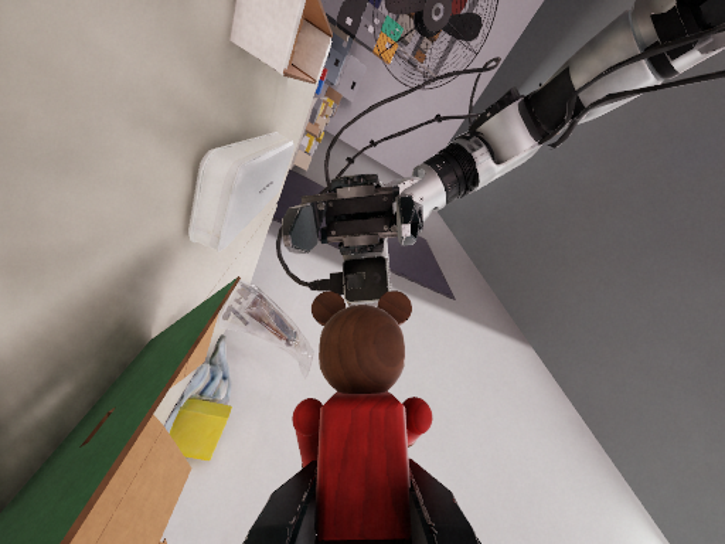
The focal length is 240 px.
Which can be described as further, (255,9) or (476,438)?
(476,438)

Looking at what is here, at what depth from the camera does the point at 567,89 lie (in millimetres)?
223

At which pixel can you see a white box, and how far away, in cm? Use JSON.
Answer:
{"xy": [234, 199], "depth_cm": 19.4}

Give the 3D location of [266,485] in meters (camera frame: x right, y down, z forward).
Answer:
(-0.224, 0.500, 0.562)

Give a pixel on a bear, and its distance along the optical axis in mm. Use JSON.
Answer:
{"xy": [364, 465], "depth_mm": 57}

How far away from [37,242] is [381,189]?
0.579ft

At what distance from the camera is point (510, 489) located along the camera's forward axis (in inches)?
34.29

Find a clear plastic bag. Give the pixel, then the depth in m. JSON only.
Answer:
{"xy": [247, 299], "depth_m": 0.593}

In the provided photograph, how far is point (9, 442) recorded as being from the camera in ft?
0.388

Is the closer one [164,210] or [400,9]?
[164,210]

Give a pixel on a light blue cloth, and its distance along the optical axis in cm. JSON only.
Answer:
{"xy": [210, 388], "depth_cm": 58.0}

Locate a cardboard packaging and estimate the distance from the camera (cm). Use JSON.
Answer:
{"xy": [121, 468], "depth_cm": 26.0}

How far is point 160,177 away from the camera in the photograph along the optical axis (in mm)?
147

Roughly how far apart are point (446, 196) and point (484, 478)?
1.058 metres

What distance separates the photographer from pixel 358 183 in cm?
18.2

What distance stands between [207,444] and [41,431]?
0.499m

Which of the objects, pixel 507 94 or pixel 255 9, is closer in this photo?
pixel 255 9

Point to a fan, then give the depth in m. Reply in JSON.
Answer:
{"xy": [431, 16], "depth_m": 0.944}

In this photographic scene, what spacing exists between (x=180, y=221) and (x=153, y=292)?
0.064 metres

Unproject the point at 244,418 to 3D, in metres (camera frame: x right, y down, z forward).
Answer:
(-0.313, 0.388, 0.635)

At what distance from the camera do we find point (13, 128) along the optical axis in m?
0.072

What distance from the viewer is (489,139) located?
272mm

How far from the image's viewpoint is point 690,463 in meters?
1.092
